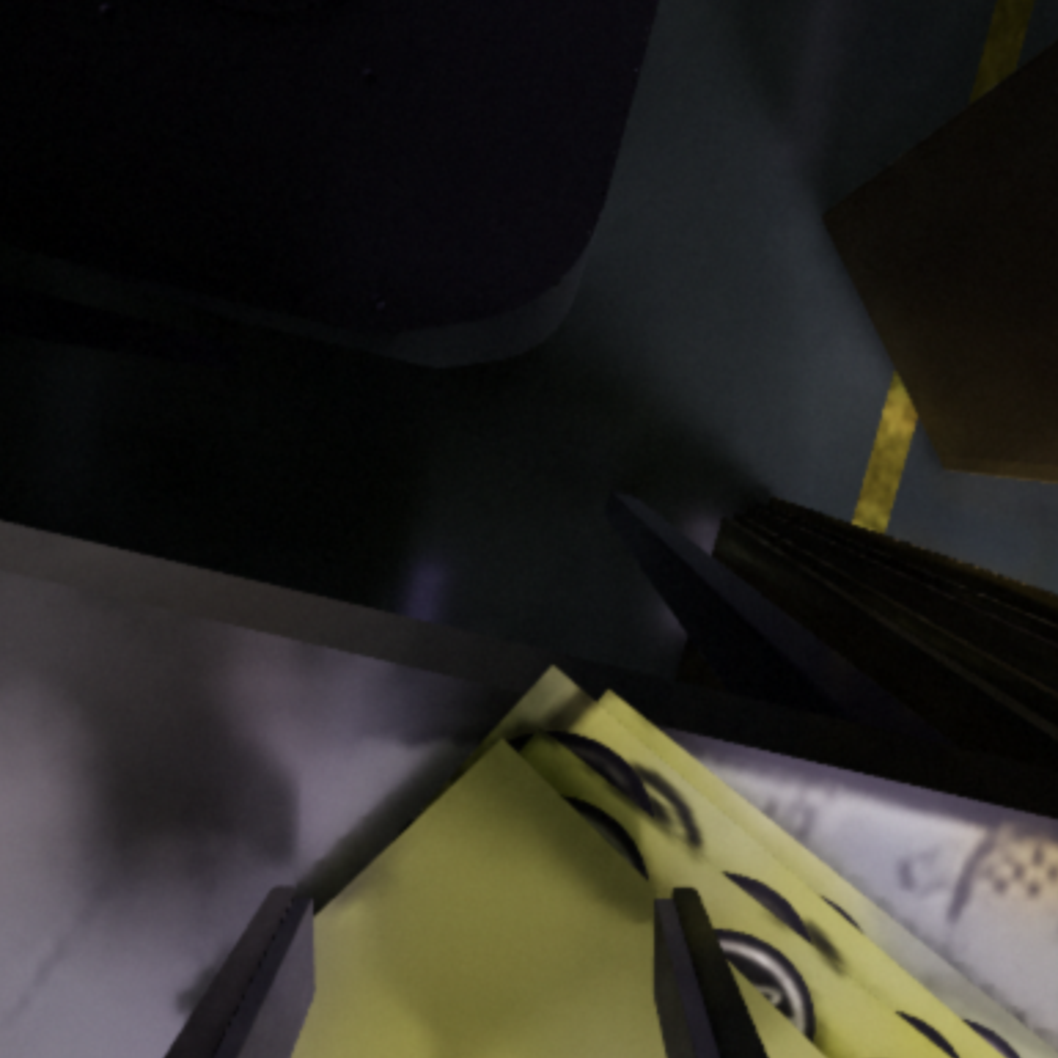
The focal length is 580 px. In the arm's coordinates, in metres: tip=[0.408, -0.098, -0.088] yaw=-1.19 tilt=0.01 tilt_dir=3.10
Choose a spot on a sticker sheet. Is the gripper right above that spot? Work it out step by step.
Sticker sheet: pixel (773, 971)
Where the gripper would land: (488, 892)
Offset right in the image ≈ 0.055 m
Offset up in the image ≈ -0.019 m
Image right, in the arm's axes = (cos(yaw), sin(yaw)) = (cos(-1.19), sin(-1.19)) = (0.372, -0.928)
Image up, in the arm's axes = (-sin(yaw), cos(yaw)) = (0.928, 0.372)
Move = offset right · image right + offset up · image up = 0.055 · (0.372, -0.928) + (-0.019) · (0.928, 0.372) = (0.003, -0.058) m
New position = tip + move = (0.408, -0.098) + (0.003, -0.058) = (0.411, -0.156) m
Length of the move = √(0.003² + (-0.058)²) = 0.058 m
Lined up (within 0.02 m)? 0.058 ≥ 0.02, so no
